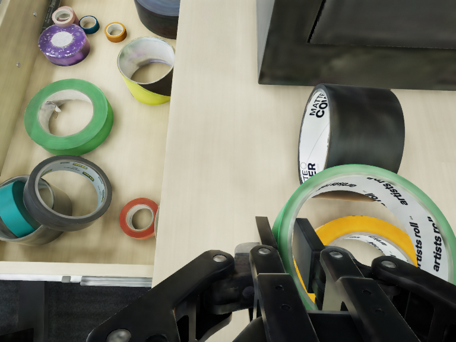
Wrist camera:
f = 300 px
How much should the hand move in the plane normal to the approach direction to point right at the green tape at (63,92) in m? Roughly is fine. Digits only. Use signs: + is right and down. -> [-0.28, -0.08]
Do you know how far the fingertips are from the tape at (144,92) in m? Roughly is fine. Digits only. -> 0.35
Tell me whether the dark grey tape at (38,211) is left or right of the end effector. -> left
I want to know how far the green tape at (63,92) is from the camera. Measure in m. Roughly is fine. Digits only. -> 0.45
